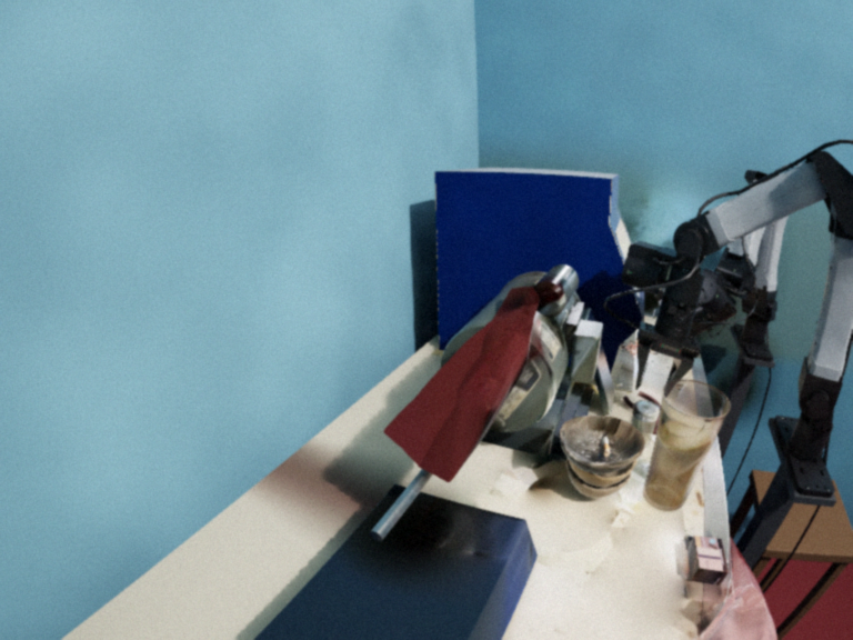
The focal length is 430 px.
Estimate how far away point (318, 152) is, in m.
0.622
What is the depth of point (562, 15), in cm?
93.4
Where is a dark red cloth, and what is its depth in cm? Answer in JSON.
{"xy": [418, 428], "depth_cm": 39.4}
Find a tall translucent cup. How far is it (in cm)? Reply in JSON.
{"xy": [696, 413], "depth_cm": 45.8}
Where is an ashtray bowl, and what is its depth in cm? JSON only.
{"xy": [580, 441], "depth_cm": 51.4}
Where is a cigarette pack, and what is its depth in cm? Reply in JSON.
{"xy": [703, 556], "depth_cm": 34.9}
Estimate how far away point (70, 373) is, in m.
0.331
